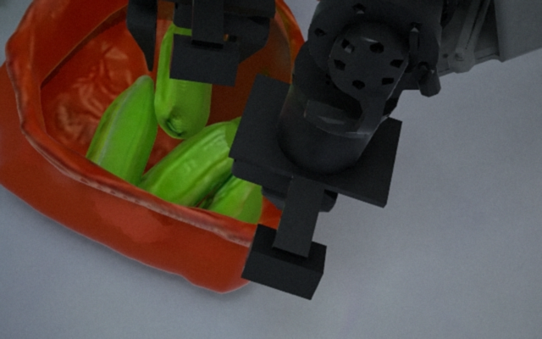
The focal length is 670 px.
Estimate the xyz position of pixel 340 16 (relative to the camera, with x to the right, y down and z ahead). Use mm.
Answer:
(31, -68, 296)

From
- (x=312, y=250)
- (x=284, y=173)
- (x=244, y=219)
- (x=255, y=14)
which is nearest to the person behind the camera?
(x=312, y=250)

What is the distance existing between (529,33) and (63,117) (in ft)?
1.289

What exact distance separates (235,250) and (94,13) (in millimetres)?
221

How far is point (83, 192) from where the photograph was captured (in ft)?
1.625

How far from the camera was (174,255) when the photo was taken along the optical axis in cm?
51.8

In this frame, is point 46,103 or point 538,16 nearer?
point 538,16

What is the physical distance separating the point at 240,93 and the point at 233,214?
12.7 centimetres

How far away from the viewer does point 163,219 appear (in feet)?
1.614

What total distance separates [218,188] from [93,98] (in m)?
0.135

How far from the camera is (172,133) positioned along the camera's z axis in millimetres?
561

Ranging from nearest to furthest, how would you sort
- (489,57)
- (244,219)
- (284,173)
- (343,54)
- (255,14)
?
(343,54) → (489,57) → (284,173) → (255,14) → (244,219)

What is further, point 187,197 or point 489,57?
point 187,197

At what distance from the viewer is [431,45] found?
0.297m

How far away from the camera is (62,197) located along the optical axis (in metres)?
0.502

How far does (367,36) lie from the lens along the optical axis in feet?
0.950

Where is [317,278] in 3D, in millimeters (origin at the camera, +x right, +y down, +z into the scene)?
(26, 60, 368)

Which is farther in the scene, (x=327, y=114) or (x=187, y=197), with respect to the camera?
(x=187, y=197)

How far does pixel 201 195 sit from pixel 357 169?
0.603 ft

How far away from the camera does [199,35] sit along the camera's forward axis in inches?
16.56

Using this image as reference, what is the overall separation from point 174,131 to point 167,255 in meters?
0.106

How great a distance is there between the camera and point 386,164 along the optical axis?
0.424 meters

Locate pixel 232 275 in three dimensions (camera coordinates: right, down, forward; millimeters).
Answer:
(-31, 84, 528)
